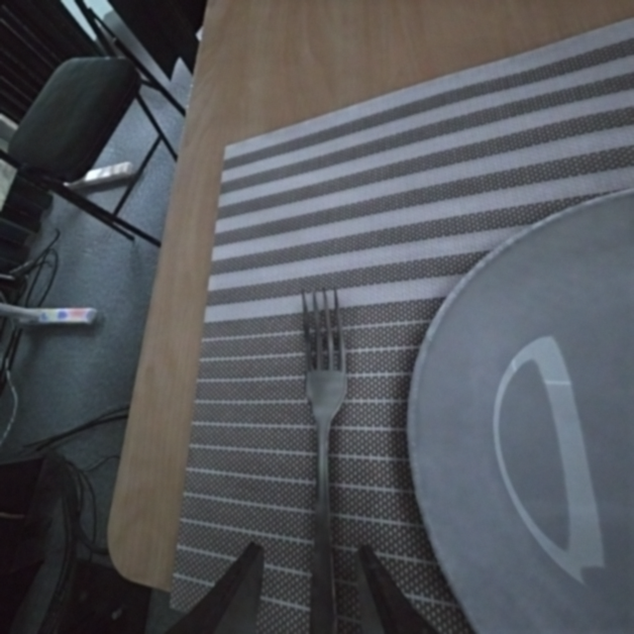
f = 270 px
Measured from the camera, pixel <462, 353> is 12 cm away.
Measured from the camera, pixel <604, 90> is 14 cm away.
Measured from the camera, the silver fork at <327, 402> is 13 cm away.
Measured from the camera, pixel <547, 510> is 10 cm away.
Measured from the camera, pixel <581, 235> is 11 cm away.
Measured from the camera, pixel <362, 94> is 19 cm away.
